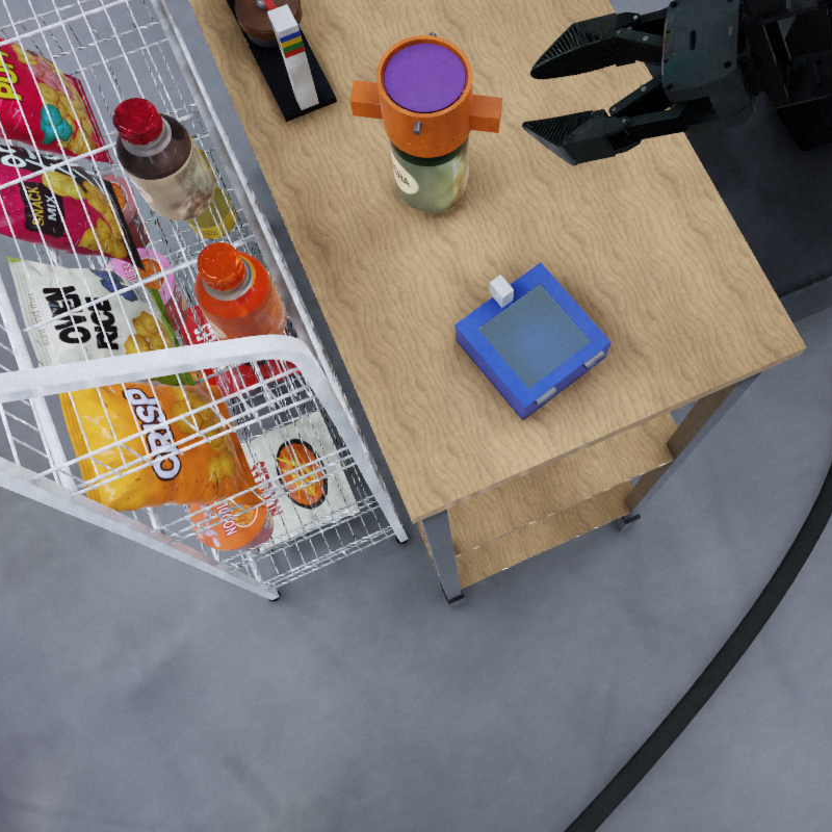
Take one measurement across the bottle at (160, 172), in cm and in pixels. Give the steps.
True size ≈ 6.6 cm
Edges: (136, 187), (199, 151)
Apparent size = √((199 − 136)² + (187 − 151)²) = 73 px
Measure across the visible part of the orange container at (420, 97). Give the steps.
True size ≈ 9.1 cm
Edges: (382, 55), (462, 143)
Apparent size = √((462 − 382)² + (143 − 55)²) = 119 px
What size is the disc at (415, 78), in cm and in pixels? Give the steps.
True size ≈ 6.3 cm
Edges: (383, 78), (465, 78)
Apparent size = 465 − 383 = 82 px
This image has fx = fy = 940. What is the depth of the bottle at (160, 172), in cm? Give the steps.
Depth = focal length × true size ÷ apparent size = 940 × 6.6 ÷ 73 = 85.0 cm
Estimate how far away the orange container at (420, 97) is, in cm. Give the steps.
Depth = focal length × true size ÷ apparent size = 940 × 9.1 ÷ 119 = 71.9 cm
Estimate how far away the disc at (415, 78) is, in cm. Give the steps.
Depth = focal length × true size ÷ apparent size = 940 × 6.3 ÷ 82 = 72.2 cm
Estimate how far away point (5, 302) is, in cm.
89.4
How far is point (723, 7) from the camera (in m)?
0.651
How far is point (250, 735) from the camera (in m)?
1.600
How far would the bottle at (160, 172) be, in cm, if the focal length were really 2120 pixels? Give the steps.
Depth = focal length × true size ÷ apparent size = 2120 × 6.6 ÷ 73 = 191.7 cm
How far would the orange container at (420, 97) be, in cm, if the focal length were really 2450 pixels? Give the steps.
Depth = focal length × true size ÷ apparent size = 2450 × 9.1 ÷ 119 = 187.4 cm
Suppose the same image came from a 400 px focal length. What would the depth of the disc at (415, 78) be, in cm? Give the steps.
Depth = focal length × true size ÷ apparent size = 400 × 6.3 ÷ 82 = 30.7 cm
